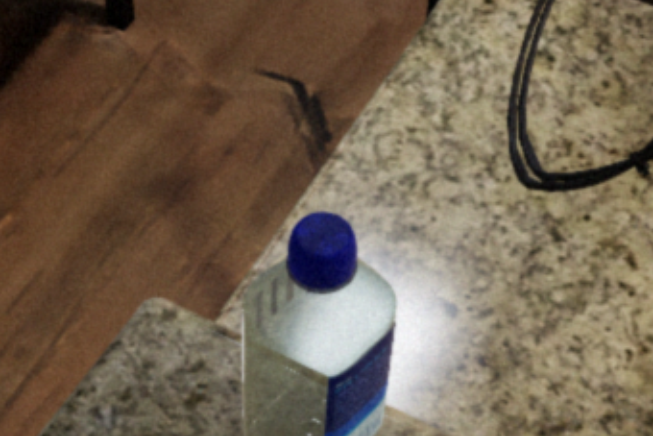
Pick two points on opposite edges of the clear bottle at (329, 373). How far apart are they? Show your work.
True size ≈ 7.2 cm
Endpoints: (242, 364), (387, 380)
Apparent size = √((387 - 242)² + (380 - 364)²) = 146 px
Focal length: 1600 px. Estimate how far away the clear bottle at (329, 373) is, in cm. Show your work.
Depth = focal length · true size / apparent size = 1600 · 7.2 / 146 = 78.9 cm
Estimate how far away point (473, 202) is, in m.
1.08
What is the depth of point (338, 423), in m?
0.77
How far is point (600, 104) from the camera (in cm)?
112.4
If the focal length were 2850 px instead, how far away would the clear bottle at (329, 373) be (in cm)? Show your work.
Depth = focal length · true size / apparent size = 2850 · 7.2 / 146 = 140.5 cm
